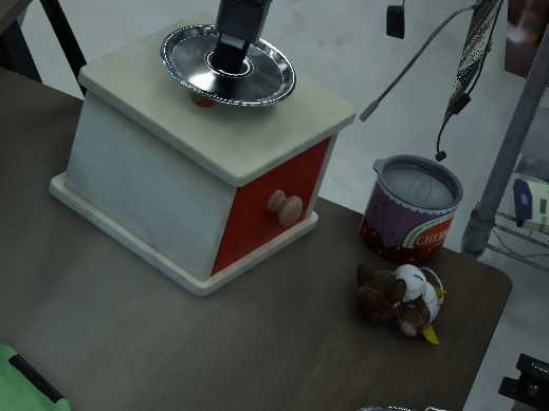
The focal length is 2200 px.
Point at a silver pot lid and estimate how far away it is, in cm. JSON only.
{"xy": [261, 77], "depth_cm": 154.9}
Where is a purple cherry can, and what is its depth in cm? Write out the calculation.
Position in the image: (392, 227)
Endpoints: (365, 212), (444, 239)
Apparent span = √((444 − 365)² + (239 − 212)²) = 83 px
Actual span ≈ 6.2 cm
Depth = focal length × actual span ÷ apparent span = 2200 × 6.2 ÷ 83 = 164.3 cm
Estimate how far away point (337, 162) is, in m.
3.035
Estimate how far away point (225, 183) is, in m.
1.504
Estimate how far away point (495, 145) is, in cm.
317.6
